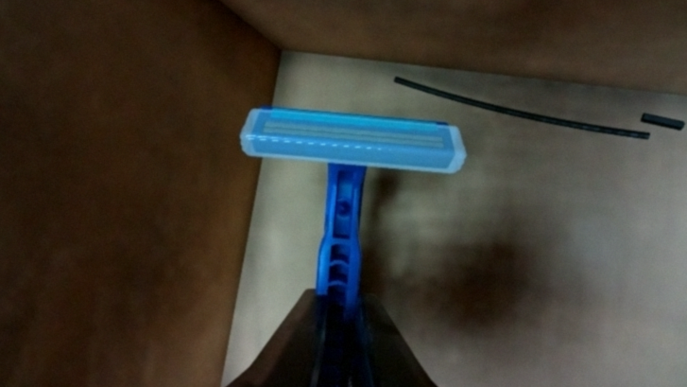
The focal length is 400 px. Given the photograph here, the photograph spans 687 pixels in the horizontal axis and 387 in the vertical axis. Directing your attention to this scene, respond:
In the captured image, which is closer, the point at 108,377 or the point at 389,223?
the point at 108,377

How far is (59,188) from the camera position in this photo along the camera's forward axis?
0.069m

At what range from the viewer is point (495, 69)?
0.360ft

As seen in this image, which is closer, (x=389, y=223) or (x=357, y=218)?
(x=357, y=218)

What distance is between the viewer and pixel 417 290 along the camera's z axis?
0.119 metres

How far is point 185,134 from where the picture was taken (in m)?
0.096

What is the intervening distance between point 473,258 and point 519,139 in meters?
0.035

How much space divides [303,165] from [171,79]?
5.1 centimetres

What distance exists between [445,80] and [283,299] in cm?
8.5

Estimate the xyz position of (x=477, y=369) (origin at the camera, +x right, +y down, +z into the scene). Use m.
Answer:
(0.038, 0.049, 0.114)

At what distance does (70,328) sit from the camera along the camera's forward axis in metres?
0.077

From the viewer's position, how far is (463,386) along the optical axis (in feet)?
0.378

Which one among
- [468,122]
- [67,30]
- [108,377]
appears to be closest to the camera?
[67,30]

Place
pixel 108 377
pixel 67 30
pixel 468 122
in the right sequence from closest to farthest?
pixel 67 30, pixel 108 377, pixel 468 122

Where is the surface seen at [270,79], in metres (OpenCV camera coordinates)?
(-0.024, -0.037, 0.129)

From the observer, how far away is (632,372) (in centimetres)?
10.4

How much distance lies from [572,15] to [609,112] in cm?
4.5

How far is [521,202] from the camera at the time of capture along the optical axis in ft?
0.366

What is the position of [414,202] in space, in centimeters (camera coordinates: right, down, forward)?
(2.1, 0.3, 12.0)

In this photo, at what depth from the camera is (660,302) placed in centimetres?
10.2

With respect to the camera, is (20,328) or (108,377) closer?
(20,328)

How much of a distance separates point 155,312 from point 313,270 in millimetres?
47

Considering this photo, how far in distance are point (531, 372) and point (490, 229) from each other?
0.130ft
